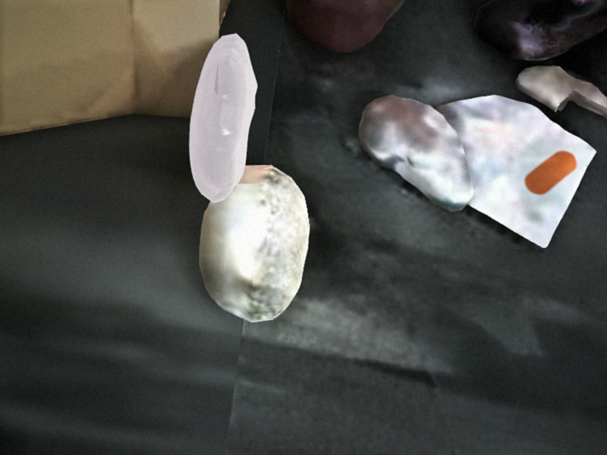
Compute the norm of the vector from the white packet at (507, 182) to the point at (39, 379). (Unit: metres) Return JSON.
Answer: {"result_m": 0.294}
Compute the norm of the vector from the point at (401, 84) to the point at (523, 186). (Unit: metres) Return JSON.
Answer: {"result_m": 0.107}
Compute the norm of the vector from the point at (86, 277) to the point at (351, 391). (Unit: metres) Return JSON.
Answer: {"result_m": 0.165}
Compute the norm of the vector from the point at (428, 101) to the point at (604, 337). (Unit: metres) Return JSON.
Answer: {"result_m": 0.185}
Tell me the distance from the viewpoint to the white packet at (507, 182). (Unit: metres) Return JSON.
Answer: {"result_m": 0.890}
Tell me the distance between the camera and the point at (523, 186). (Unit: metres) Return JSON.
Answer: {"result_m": 0.888}
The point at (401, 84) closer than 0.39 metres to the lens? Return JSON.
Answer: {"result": false}
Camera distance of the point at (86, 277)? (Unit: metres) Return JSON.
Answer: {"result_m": 0.860}
